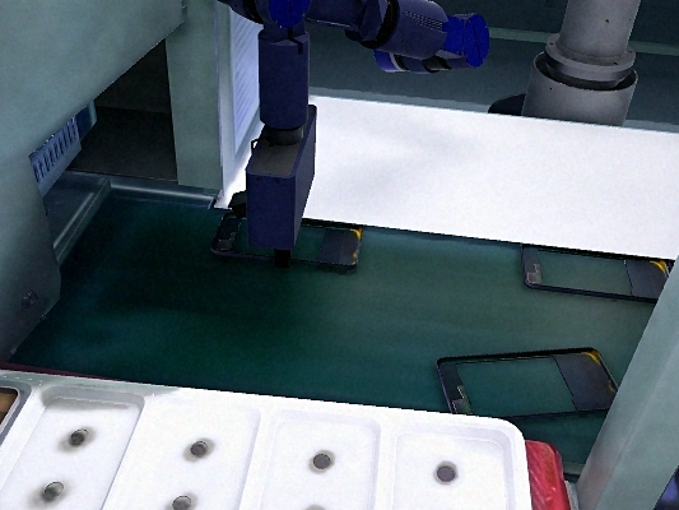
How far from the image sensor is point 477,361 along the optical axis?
709 mm

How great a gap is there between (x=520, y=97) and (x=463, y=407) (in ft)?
4.301

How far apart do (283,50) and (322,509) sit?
381mm

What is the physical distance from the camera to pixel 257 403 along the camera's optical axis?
0.601 m

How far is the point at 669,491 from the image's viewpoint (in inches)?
23.48

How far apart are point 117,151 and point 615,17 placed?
0.729 m

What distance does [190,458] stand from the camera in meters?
0.569

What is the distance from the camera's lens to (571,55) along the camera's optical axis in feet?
3.599

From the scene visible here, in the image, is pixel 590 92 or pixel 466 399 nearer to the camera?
pixel 466 399

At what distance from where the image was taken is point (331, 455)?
0.573m

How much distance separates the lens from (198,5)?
0.759 meters

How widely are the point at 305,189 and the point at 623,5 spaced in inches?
23.83

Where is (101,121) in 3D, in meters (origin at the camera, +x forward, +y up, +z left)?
(1.028, 0.189, 0.338)

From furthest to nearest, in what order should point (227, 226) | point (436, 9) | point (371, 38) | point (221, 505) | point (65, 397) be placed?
1. point (227, 226)
2. point (436, 9)
3. point (371, 38)
4. point (65, 397)
5. point (221, 505)

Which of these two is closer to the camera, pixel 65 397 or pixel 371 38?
pixel 65 397

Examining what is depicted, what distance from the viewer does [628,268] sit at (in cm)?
83.6

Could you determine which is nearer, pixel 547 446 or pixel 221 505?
pixel 221 505

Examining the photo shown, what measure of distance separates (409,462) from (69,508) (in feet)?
0.846

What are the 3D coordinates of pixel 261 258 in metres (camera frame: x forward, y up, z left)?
(0.807, -0.004, 0.087)

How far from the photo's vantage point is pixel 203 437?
1.917 feet

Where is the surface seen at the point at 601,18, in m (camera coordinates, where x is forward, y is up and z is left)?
(1.049, 0.342, -0.380)

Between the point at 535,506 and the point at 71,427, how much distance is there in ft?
1.224

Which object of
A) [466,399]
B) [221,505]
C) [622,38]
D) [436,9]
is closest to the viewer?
[221,505]
